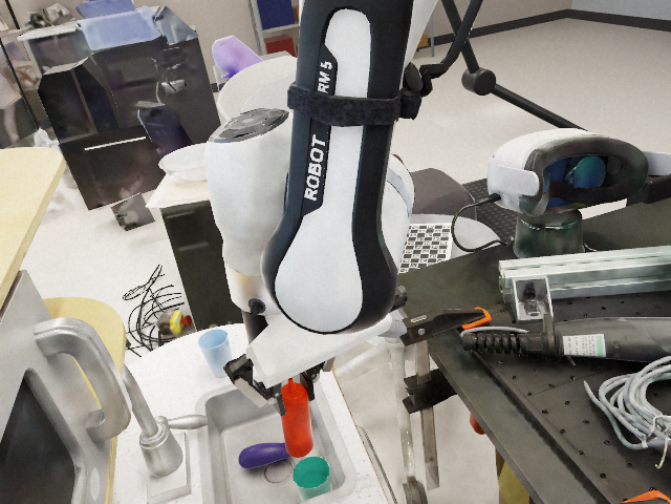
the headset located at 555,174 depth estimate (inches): 27.6
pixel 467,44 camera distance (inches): 29.9
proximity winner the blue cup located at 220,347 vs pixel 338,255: pixel 338,255
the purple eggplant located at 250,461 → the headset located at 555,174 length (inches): 22.6
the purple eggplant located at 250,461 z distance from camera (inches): 29.5
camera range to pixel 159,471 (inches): 26.1
